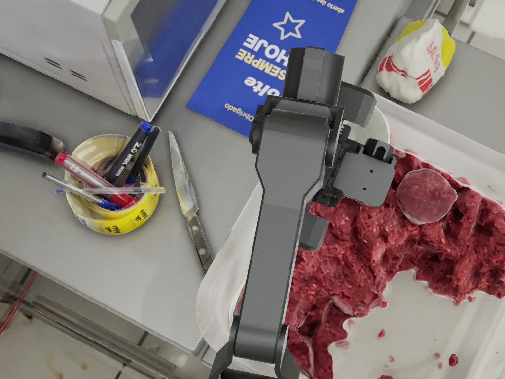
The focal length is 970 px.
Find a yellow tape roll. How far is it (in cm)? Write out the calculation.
Pixel: (88, 210)
Endpoints: (74, 213), (151, 214)
Apparent size = √((151 - 74)² + (214 - 213)²) = 77 px
Physical size ≈ 10.3 cm
Distance from the camera = focal length × physical size / apparent size = 970 × 10.3 / 77 = 129.8 cm
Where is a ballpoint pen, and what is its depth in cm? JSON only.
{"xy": [88, 195], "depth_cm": 126.5}
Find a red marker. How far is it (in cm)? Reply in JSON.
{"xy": [73, 169], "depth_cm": 126.1}
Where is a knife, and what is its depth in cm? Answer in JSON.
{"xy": [204, 259], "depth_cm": 127.3}
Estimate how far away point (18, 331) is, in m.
2.205
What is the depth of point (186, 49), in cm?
134.2
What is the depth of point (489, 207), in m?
1.258
